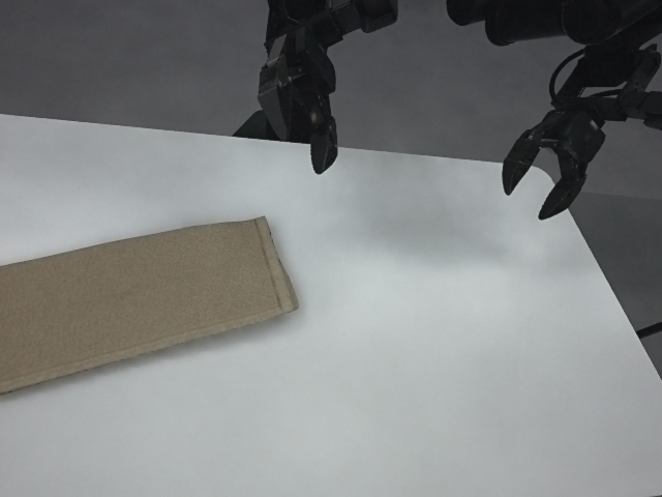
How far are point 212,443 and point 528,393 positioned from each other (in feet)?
1.397

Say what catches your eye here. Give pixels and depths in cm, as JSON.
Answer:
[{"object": "long brown towel", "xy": [104, 325], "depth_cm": 44.1}]

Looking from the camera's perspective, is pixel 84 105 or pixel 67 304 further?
pixel 84 105

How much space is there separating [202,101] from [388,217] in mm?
1591

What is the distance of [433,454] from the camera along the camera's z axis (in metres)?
0.450

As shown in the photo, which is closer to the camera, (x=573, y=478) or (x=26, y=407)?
(x=26, y=407)

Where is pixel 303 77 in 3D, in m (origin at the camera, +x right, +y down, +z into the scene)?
(-0.035, -0.216, 0.461)

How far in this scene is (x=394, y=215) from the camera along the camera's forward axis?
65.3cm

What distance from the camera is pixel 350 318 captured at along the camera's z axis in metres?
0.527

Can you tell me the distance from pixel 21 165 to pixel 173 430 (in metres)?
0.470

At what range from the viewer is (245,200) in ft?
1.991

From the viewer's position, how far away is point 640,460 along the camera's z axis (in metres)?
0.496

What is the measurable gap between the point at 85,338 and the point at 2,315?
10.1 centimetres

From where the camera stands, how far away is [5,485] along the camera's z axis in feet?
1.176

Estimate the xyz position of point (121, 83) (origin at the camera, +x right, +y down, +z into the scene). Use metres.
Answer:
(-1.043, -0.822, 1.819)

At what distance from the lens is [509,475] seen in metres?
0.453

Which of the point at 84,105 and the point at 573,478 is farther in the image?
the point at 84,105

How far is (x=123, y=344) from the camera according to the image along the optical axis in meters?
0.434
